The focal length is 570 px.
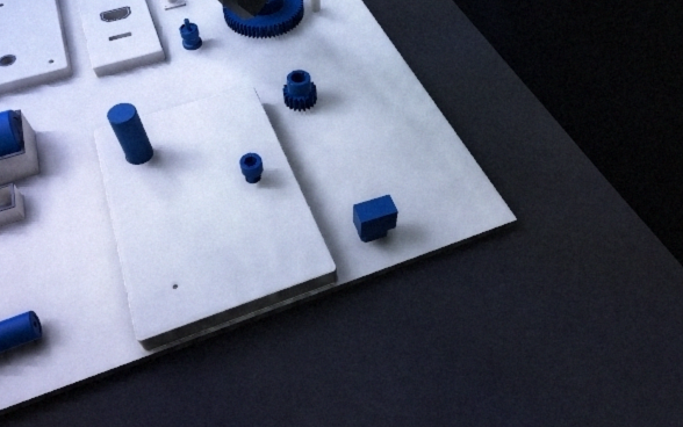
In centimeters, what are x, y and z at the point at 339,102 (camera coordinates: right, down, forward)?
(-0.1, -7.6, 38.5)

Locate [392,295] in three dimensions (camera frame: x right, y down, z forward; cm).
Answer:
(2.8, 4.5, 31.3)

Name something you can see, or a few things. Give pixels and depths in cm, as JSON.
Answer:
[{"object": "blue gear", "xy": [303, 87], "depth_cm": 36.7}]

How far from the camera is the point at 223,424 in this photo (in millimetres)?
275

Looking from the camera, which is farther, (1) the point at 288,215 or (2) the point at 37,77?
(2) the point at 37,77

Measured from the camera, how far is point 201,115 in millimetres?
360

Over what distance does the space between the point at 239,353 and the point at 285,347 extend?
0.023 m

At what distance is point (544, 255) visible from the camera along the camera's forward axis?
1.070 ft

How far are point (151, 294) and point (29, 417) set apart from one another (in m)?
0.080

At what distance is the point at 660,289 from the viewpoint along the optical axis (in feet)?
1.032

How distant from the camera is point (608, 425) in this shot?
0.275m

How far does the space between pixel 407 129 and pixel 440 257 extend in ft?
0.305

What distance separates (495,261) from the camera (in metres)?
0.324

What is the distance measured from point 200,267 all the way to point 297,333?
62 millimetres

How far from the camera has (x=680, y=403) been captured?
281mm

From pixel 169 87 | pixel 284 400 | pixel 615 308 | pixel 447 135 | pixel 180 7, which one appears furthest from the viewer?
pixel 180 7

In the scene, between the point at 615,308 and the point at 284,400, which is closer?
the point at 284,400

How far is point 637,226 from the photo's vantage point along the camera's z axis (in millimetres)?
337
